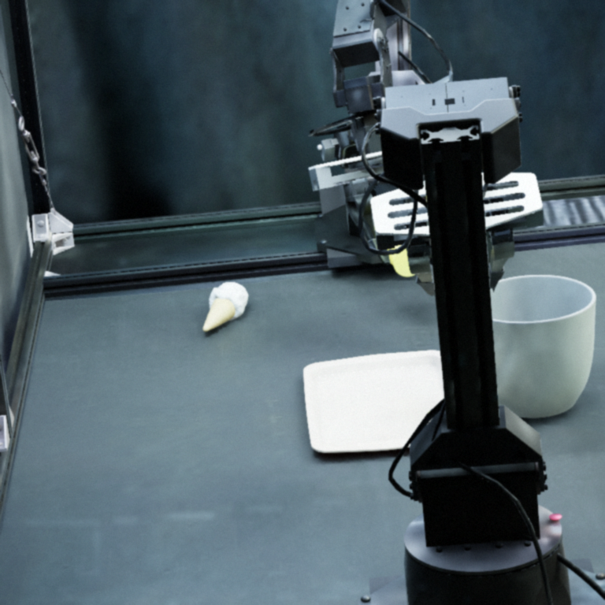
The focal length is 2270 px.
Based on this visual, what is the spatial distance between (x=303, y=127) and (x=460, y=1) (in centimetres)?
25.2

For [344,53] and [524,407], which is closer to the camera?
[524,407]

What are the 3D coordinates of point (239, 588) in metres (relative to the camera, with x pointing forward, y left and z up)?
(1.942, 0.054, -0.244)

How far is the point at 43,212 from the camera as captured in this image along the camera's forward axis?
279.0 centimetres

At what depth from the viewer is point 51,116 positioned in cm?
276.6

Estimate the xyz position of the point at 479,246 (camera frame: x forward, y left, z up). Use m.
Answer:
(1.613, -0.126, 0.039)

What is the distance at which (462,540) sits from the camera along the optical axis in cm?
175.4

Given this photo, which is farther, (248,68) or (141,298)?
(248,68)

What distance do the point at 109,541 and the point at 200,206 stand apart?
87.8 cm

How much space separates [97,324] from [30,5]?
42.8 cm

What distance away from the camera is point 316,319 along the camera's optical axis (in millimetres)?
2496

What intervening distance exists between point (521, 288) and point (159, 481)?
1.350 ft

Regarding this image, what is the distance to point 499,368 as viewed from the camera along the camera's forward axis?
2.176m

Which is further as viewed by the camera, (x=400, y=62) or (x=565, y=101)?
(x=565, y=101)

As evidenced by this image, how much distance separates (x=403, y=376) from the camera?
91.42 inches

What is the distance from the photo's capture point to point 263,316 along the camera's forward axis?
251.9 centimetres

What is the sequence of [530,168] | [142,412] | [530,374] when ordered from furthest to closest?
[530,168] > [142,412] > [530,374]

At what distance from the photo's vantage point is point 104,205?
2.819 meters

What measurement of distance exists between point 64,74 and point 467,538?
117.0cm

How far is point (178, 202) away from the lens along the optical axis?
284.8cm

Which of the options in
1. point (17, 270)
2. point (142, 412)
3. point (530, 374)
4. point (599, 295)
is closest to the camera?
point (530, 374)

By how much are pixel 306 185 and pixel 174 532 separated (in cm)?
92.5

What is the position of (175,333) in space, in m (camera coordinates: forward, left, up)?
(2.496, 0.140, -0.034)
